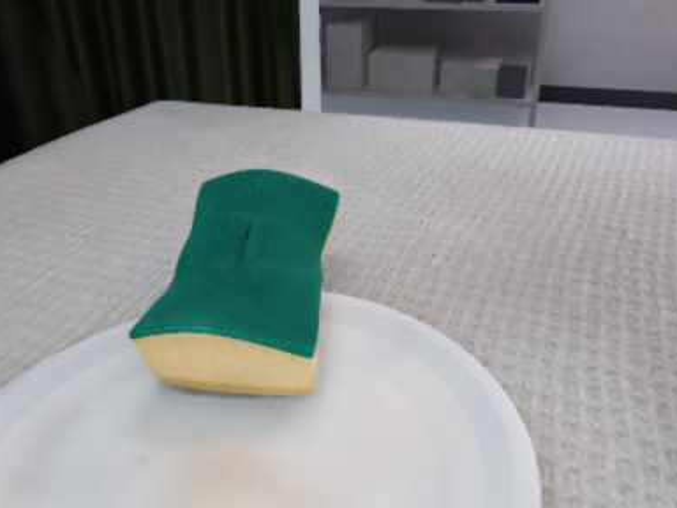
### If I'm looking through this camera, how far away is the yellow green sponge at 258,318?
216 millimeters

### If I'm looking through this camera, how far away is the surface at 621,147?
477 millimeters

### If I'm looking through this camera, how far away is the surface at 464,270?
310 millimeters

